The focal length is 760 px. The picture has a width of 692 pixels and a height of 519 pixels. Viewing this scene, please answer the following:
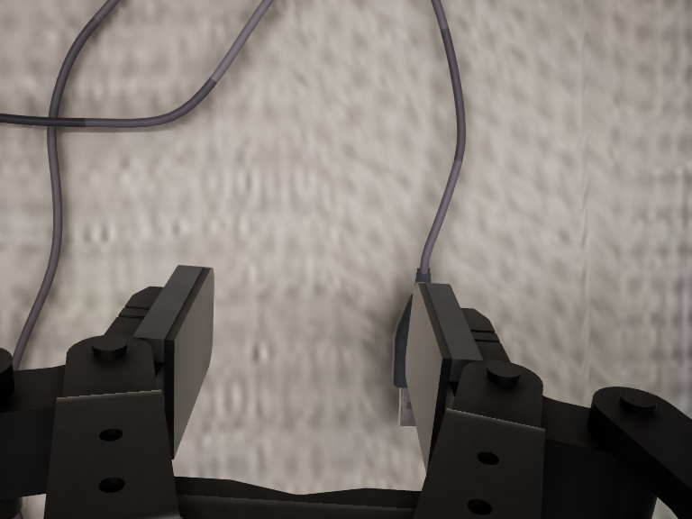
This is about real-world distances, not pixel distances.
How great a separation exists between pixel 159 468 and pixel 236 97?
0.169 m

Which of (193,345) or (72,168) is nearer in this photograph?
(193,345)

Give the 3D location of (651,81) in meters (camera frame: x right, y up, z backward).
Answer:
(0.097, 0.056, -0.240)

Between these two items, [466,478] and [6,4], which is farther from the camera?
[6,4]

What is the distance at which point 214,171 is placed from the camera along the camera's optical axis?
23.2 centimetres

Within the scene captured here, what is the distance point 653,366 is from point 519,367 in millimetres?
152

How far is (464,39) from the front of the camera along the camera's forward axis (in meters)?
0.234

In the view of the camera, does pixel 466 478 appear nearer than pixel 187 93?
Yes

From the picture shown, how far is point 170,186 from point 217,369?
0.059 meters

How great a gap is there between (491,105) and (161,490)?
0.617ft

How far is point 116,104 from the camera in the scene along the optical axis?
0.228 meters

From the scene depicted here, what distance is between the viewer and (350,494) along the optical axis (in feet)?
0.286

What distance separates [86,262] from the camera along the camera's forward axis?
0.231 metres

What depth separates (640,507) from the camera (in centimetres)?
10.7

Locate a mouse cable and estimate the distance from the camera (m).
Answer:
(182, 110), 0.222 m

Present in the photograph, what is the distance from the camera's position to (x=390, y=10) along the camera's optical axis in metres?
0.231

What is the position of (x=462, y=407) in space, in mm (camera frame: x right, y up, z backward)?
(16, -20, -104)

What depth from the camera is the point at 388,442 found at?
0.243 metres
